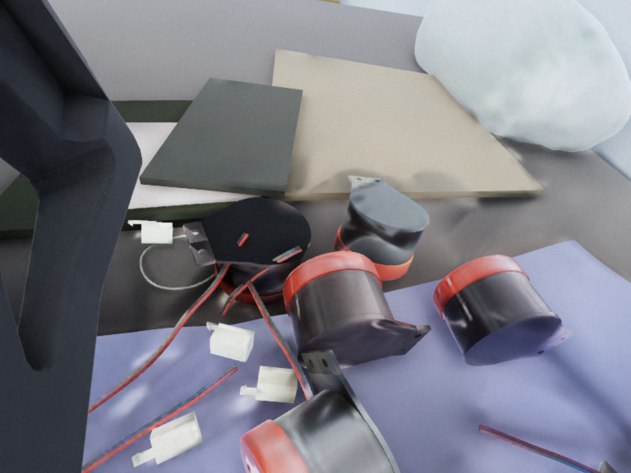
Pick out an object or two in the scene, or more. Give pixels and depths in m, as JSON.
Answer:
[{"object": "buzzer", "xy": [335, 282], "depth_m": 0.163}, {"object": "dark rectangular slab", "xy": [242, 146], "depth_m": 0.285}]

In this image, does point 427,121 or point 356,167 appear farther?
point 427,121

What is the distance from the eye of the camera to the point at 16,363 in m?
0.040

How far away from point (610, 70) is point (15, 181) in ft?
1.704

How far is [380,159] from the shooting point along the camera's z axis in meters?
0.321

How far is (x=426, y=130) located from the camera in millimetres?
377

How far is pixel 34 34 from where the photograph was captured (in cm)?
6.1

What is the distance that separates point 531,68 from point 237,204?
0.341 metres

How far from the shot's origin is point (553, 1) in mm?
367

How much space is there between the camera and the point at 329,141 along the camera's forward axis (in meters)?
0.327

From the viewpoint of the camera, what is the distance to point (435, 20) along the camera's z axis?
48.6 cm

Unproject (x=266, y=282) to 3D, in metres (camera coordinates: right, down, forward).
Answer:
(-0.026, 0.025, 0.188)

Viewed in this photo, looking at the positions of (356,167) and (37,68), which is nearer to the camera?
(37,68)

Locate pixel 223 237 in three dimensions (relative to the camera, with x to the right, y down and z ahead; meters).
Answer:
(-0.047, 0.001, 0.181)

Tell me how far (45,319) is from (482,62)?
46.7cm

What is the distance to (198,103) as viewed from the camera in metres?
0.320

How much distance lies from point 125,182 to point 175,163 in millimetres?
187

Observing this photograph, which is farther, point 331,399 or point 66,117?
point 331,399
